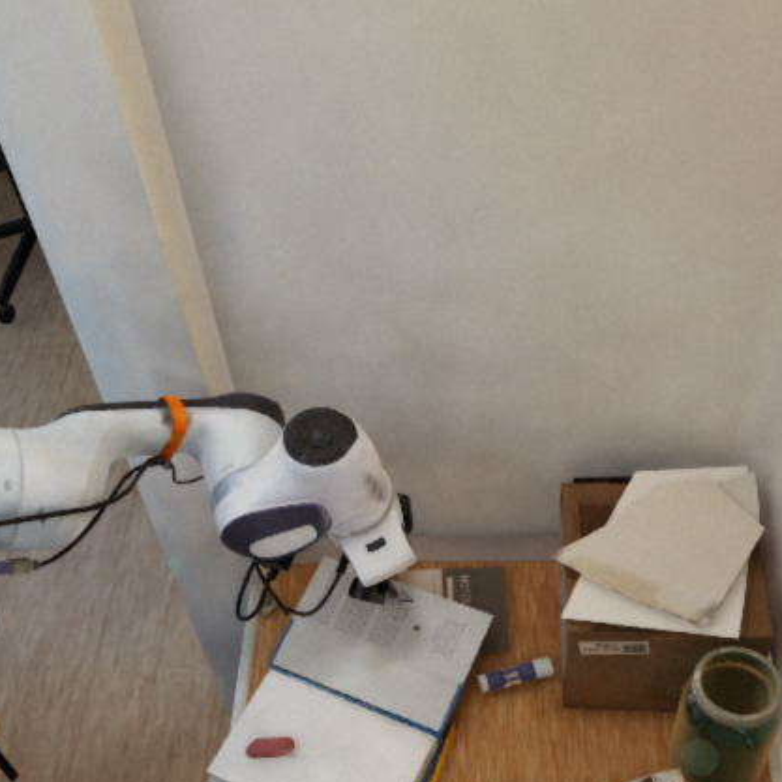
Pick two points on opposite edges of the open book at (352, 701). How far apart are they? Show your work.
Physical size ≈ 23.5 cm
Endpoints: (270, 660), (442, 746)
Size in the image = √((442 - 270)² + (746 - 660)²) = 192 px
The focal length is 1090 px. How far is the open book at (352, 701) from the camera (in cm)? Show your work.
Distance = focal length × physical size / size in the image = 1090 × 23.5 / 192 = 133.4 cm
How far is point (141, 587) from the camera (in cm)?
243.3
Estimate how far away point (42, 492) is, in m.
0.948
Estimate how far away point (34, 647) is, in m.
2.369
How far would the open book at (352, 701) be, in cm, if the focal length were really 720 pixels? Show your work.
Distance = focal length × physical size / size in the image = 720 × 23.5 / 192 = 88.1 cm
